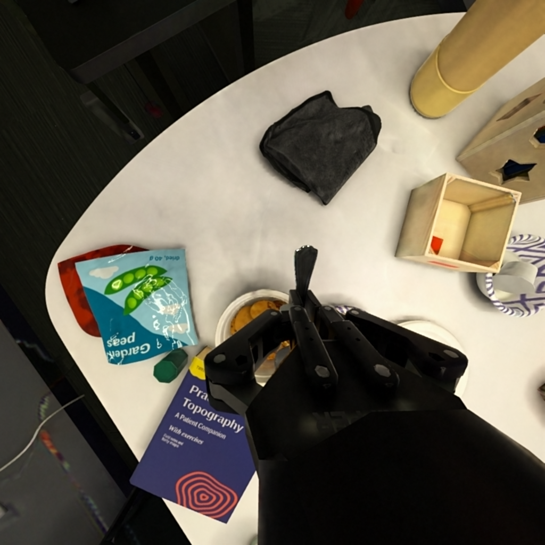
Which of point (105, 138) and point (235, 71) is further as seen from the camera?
point (105, 138)

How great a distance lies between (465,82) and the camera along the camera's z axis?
24.6cm

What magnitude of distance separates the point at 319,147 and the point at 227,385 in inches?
13.05

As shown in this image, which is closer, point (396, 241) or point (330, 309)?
point (330, 309)

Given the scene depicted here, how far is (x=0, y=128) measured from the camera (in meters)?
0.936

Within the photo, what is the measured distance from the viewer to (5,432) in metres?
0.773

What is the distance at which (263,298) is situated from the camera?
299 millimetres

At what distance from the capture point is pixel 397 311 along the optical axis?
32.7 centimetres

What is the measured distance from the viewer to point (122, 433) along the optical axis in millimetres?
312

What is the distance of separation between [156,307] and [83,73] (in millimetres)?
306

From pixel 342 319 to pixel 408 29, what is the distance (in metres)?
0.541

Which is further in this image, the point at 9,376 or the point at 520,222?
the point at 9,376

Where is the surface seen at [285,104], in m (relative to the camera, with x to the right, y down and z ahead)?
(0.023, -0.299, 0.292)

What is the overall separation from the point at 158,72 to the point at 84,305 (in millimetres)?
938

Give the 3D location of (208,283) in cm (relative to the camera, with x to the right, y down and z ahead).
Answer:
(-11.8, 2.0, 30.4)

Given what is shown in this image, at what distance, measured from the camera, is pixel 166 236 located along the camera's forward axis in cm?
29.5

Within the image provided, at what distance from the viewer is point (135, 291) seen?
253mm
